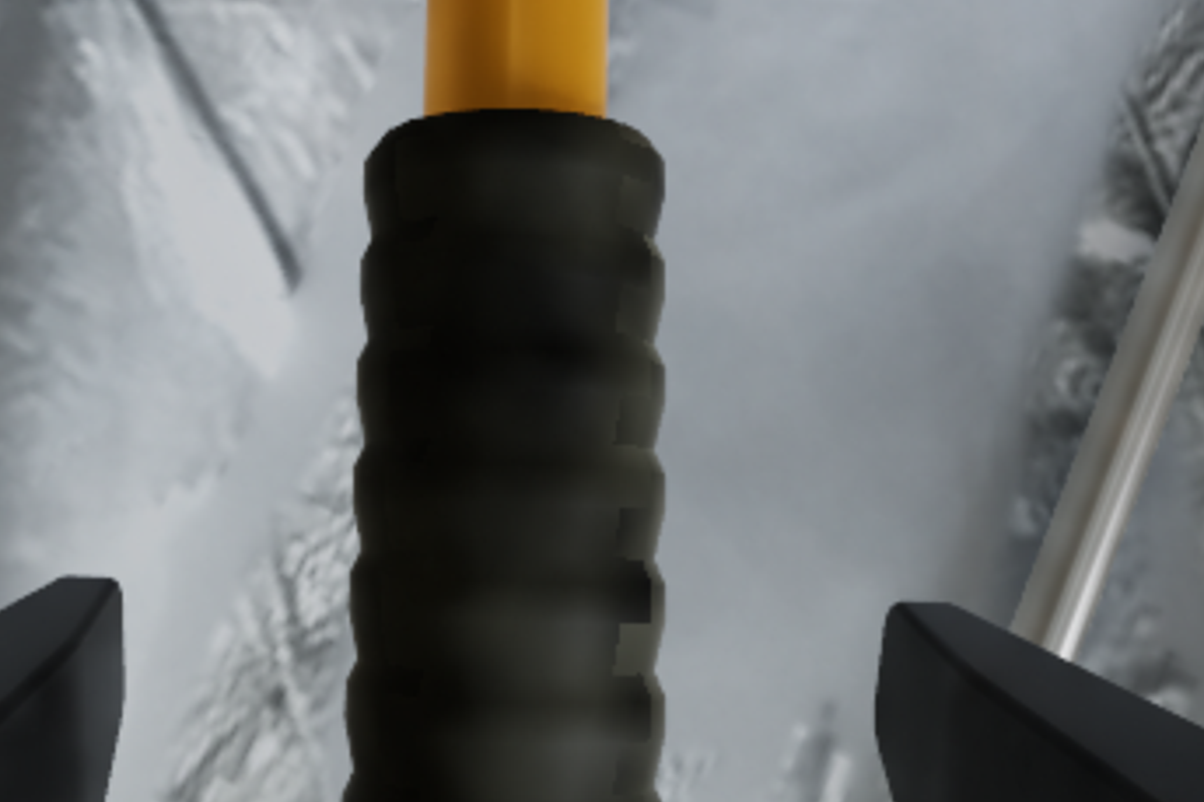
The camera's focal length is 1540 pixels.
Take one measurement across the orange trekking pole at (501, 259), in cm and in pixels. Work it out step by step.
Real span ≈ 2.6 cm
Edge pixels: (361, 259), (664, 259)
Apparent span = 664 - 361 = 303 px
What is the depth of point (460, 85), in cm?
13.3
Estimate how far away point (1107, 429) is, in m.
0.265
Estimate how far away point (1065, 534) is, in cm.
26.2
